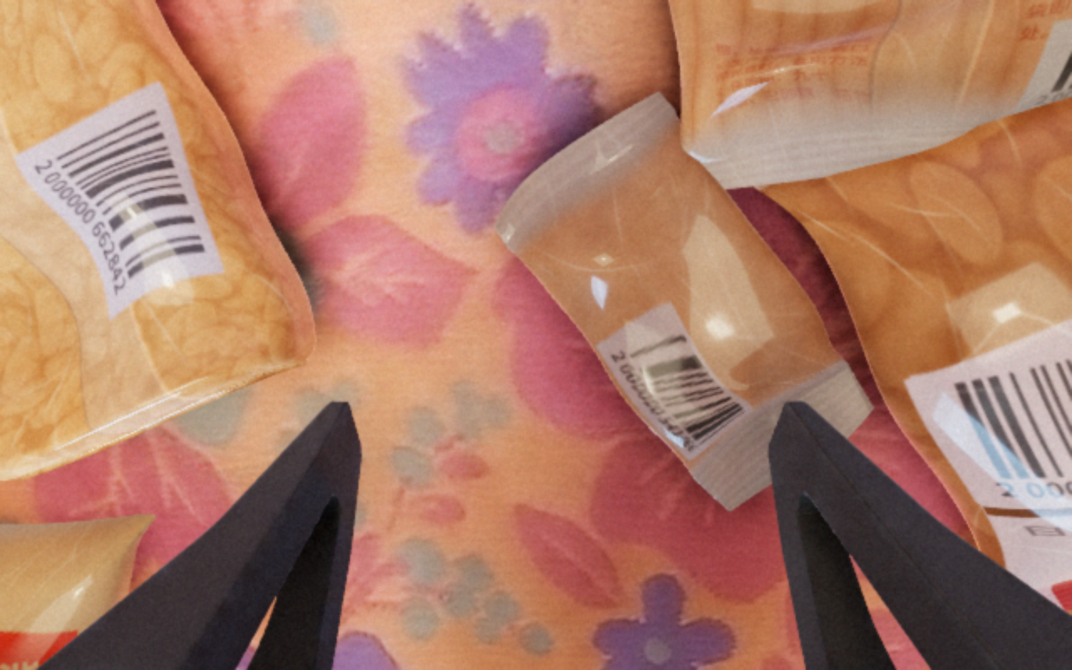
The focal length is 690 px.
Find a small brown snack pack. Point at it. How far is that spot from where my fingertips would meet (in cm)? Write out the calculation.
Where the fingertips would meet: at (566, 422), depth ≈ 11.9 cm
Small brown snack pack: at (690, 288), depth ≈ 13.6 cm
Ahead = object depth - fingertip depth = 13.6 - 11.9 = 1.7 cm
Right of the fingertips ≈ 2.5 cm
Down from the fingertips ≈ -2.4 cm
Distance = √(ahead² + right² + down²) = √(1.7² + 2.5² + (-2.4)²) = 3.9 cm
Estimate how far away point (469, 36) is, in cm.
13.6
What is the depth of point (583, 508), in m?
0.162
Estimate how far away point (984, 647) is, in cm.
6.6
